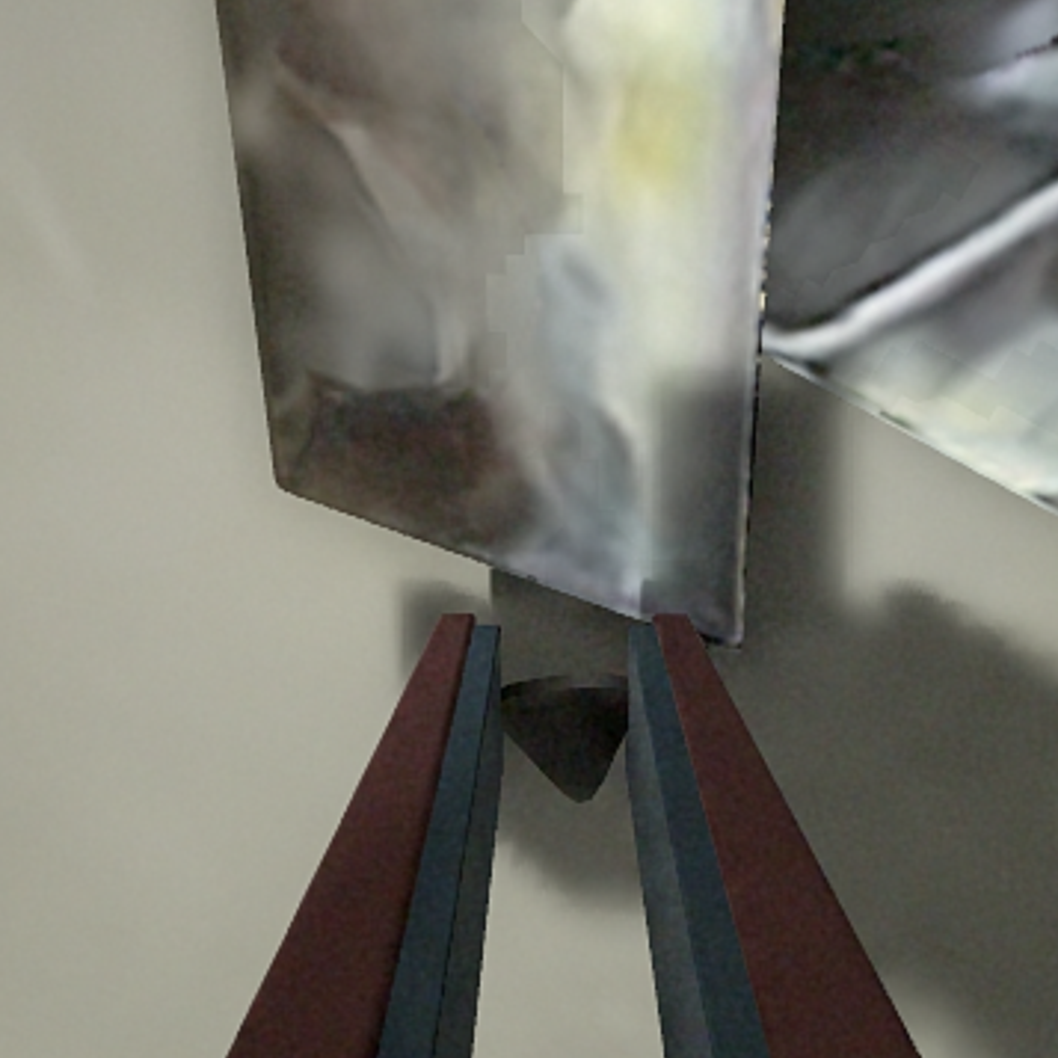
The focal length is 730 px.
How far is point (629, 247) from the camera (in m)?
0.09
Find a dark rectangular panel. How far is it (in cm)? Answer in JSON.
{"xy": [1056, 84], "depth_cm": 9.1}
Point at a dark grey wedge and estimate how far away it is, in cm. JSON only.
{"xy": [573, 724], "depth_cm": 8.5}
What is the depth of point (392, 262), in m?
0.10
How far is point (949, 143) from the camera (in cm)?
9.3
